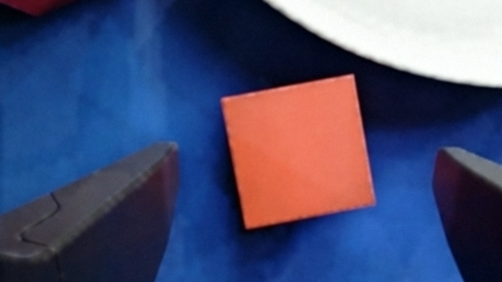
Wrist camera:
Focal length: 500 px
Operator: What is the lateral distance, with direction, from the gripper tips to the spot at pixel x=273, y=58? [m]
Robot: left: 0.008 m
Operator: Range to the spot at pixel x=273, y=58? [m]
Robot: about 0.139 m
Operator: Up or down from the gripper's aim in the wrist cam: how far to the spot at pixel x=273, y=58? [m]
Robot: up: 0.015 m
